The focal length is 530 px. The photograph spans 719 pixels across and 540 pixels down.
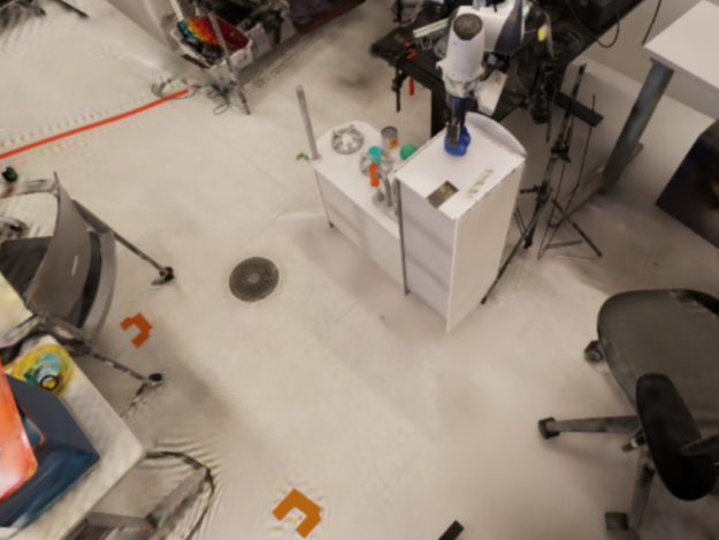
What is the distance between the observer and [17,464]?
1260 mm

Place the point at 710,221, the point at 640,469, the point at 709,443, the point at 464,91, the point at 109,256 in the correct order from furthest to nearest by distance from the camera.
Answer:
the point at 710,221
the point at 109,256
the point at 640,469
the point at 464,91
the point at 709,443

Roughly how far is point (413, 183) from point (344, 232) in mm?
868

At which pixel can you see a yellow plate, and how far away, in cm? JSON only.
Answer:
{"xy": [60, 351], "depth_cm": 169.4}

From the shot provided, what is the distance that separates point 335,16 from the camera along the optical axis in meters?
3.02

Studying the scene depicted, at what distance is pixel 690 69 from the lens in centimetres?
169.9

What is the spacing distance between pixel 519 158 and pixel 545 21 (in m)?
0.38

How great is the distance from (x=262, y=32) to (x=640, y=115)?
1901 mm

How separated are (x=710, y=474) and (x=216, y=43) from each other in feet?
8.97

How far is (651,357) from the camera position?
1568 millimetres

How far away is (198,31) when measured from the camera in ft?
9.20

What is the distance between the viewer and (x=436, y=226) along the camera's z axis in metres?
1.64

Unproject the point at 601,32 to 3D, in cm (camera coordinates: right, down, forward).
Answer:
(88.8, -86.9, 196.3)

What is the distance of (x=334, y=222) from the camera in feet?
7.94

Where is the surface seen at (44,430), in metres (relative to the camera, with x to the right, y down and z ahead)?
(-0.779, 0.397, 1.328)

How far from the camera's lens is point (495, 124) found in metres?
1.56

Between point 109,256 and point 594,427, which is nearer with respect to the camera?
point 594,427

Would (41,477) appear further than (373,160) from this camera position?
No
